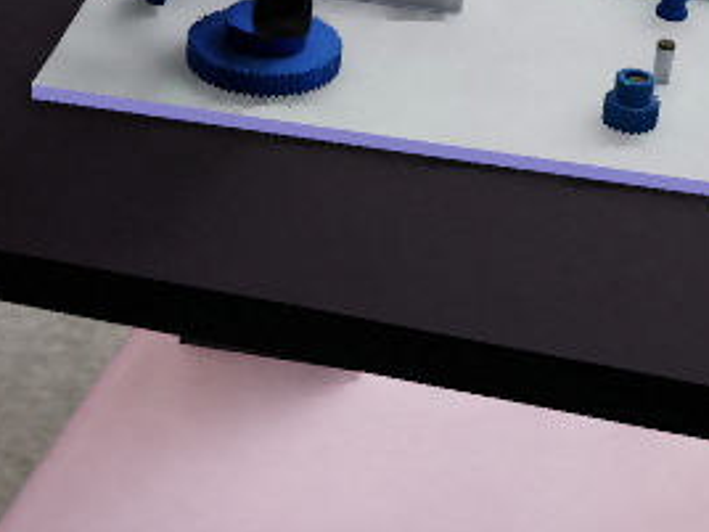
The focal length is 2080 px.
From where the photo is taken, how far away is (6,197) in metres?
0.74

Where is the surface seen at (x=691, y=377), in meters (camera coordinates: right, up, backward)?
(0.111, -0.037, -0.684)

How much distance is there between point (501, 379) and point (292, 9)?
0.17 metres

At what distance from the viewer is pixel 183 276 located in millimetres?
711

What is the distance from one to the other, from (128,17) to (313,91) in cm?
9.4

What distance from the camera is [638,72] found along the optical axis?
80.5 cm

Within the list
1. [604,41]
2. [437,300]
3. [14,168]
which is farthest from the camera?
[604,41]

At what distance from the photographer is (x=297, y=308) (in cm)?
70.2

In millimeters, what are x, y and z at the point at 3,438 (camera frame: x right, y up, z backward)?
(-329, -161, -1972)

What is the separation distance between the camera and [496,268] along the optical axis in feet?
2.39

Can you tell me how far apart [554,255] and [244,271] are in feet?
0.36

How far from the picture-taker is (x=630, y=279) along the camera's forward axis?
730 millimetres

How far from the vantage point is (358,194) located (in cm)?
76.5

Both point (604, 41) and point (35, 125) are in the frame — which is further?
point (604, 41)

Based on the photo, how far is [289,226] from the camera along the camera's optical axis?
74.3 centimetres

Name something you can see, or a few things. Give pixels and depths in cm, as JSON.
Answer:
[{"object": "large blue round gear", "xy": [239, 51], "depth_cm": 81.4}, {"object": "small blue gear", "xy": [620, 109], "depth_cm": 79.9}]

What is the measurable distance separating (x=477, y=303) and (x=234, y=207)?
10.0cm
